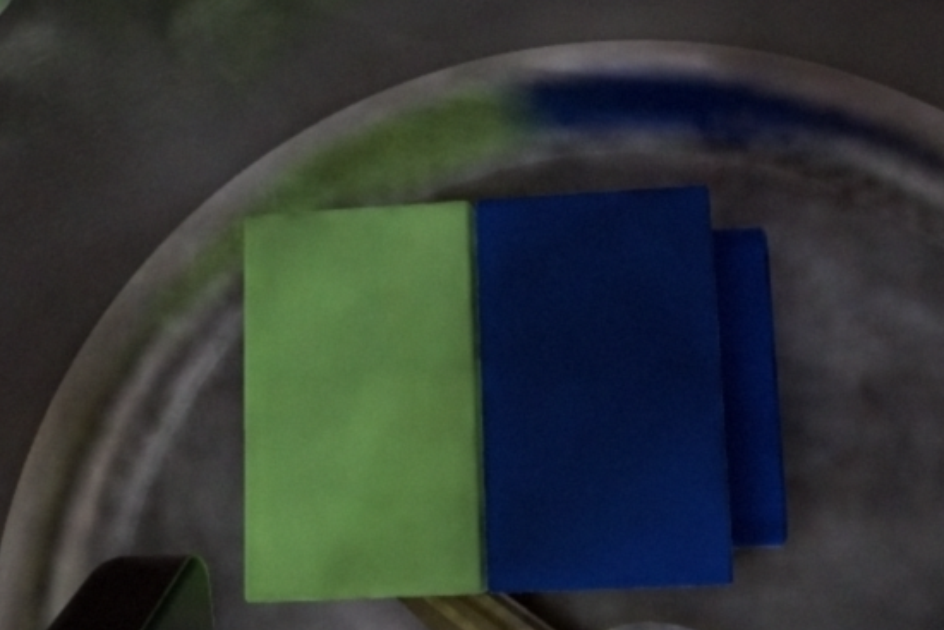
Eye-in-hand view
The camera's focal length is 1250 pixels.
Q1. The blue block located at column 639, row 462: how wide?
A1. Looks like 2.4 centimetres.

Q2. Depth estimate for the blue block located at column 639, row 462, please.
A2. Estimated at 9.7 centimetres.

